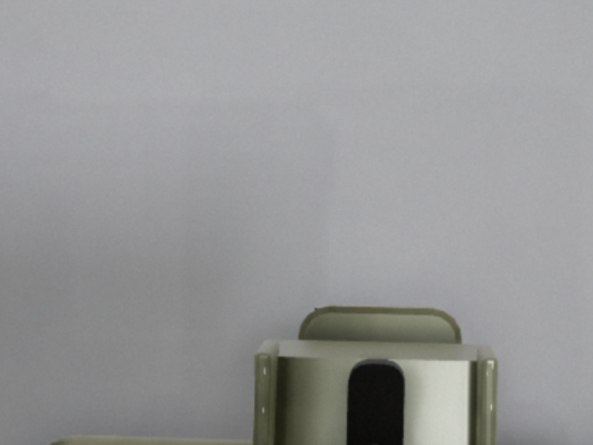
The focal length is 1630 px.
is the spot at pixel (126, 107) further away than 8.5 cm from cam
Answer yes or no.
yes
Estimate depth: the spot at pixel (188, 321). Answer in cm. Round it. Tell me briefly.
Around 18 cm.
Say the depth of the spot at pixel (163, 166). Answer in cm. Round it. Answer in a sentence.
I'd say 17 cm.
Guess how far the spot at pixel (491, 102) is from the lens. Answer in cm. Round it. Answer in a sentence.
It's about 17 cm away.
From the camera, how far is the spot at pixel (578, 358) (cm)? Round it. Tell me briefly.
Approximately 17 cm.
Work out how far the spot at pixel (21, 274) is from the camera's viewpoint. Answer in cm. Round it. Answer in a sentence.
It's 18 cm away.
